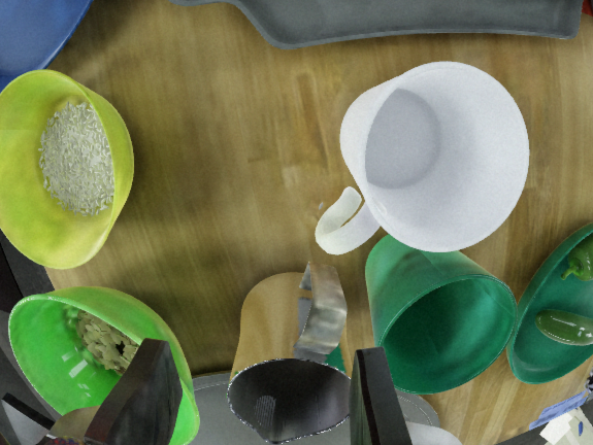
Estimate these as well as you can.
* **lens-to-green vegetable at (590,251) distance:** 0.174 metres
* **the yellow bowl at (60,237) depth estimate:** 0.181 metres
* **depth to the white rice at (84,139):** 0.177 metres
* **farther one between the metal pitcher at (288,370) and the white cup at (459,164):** the metal pitcher
